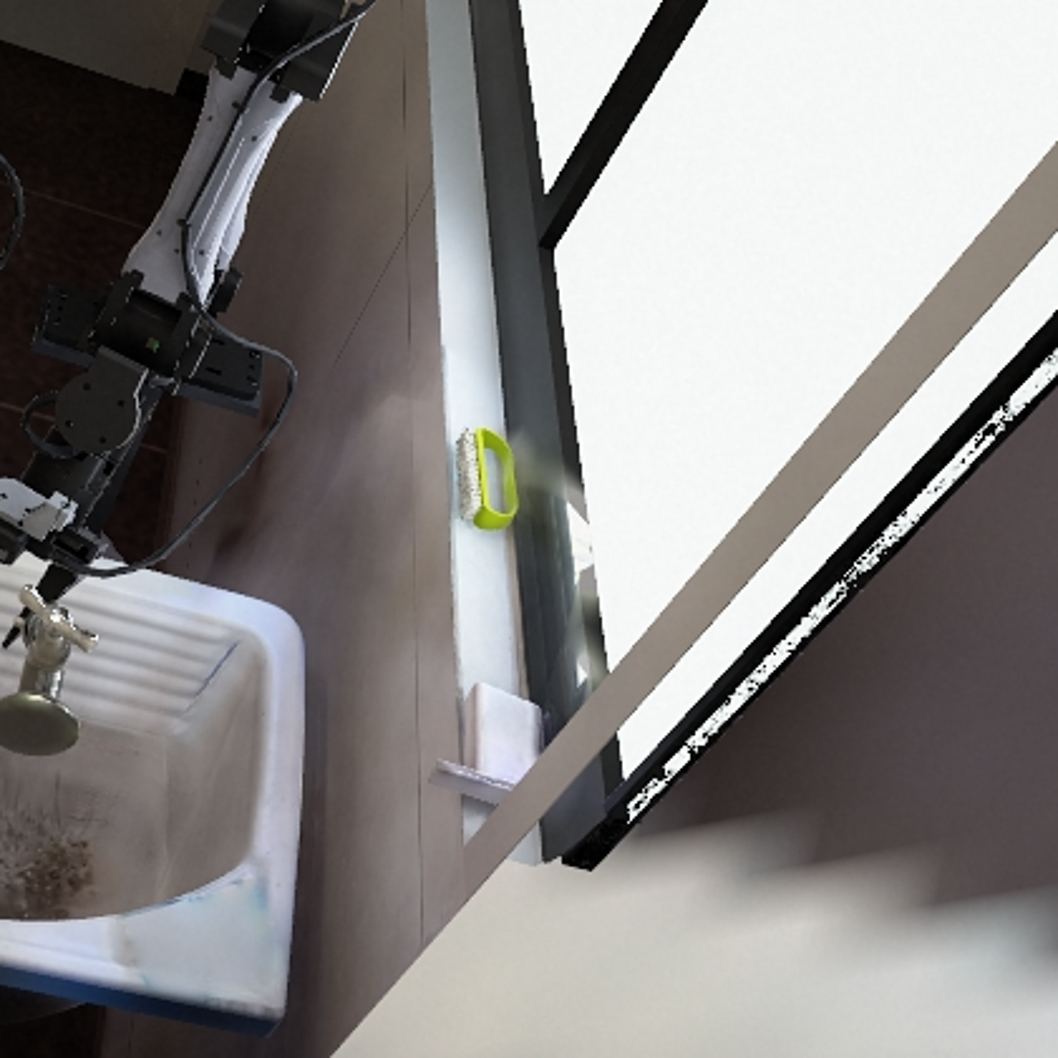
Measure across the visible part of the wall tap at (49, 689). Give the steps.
Real size: about 6.7 cm
Opposite edges: (17, 752), (70, 649)
Size in the image = sqrt((70 - 17)^2 + (752 - 649)^2) = 116 px
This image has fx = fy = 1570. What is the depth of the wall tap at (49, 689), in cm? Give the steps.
Depth = focal length * real size / size in the image = 1570 * 6.7 / 116 = 90.7 cm
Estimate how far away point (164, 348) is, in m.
1.16
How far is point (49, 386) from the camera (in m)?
2.81
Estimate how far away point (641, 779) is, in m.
1.00
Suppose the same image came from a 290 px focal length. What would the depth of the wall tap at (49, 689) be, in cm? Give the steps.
Depth = focal length * real size / size in the image = 290 * 6.7 / 116 = 16.8 cm
